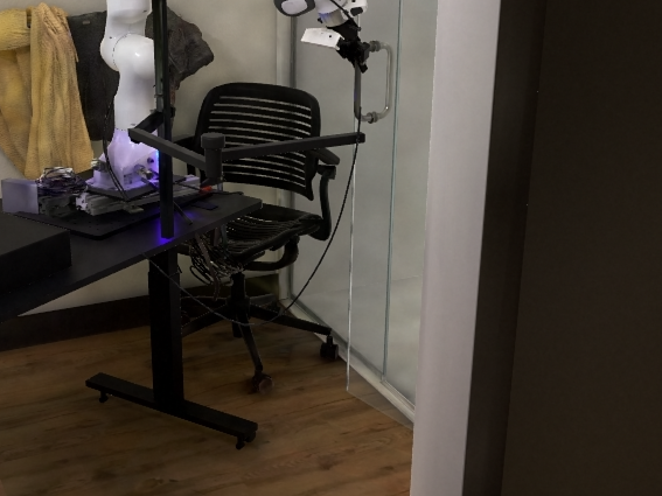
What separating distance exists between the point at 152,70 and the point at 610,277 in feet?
5.19

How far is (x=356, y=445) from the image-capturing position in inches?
125.28

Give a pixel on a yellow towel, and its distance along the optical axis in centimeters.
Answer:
[48, 68], 331.8 centimeters

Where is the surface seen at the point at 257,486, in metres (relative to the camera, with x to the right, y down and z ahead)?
(-0.204, 0.660, 2.970)

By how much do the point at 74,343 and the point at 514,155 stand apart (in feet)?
9.00

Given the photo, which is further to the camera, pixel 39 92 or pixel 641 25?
pixel 39 92

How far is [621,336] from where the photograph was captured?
4.998 feet

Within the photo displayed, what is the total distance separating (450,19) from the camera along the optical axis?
4.382ft

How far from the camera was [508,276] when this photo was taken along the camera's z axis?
138.1 cm

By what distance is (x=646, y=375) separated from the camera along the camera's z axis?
5.166 feet

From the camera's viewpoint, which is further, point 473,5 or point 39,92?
point 39,92

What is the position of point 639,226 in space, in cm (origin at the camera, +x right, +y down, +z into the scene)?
(42.3, -2.9, 146.7)

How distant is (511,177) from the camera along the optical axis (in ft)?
4.37

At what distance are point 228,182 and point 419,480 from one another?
2.44 meters

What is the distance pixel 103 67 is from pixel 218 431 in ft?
3.98

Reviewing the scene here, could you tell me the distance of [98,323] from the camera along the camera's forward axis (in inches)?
151.22

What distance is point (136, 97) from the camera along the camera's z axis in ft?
9.16

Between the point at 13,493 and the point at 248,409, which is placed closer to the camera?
the point at 13,493
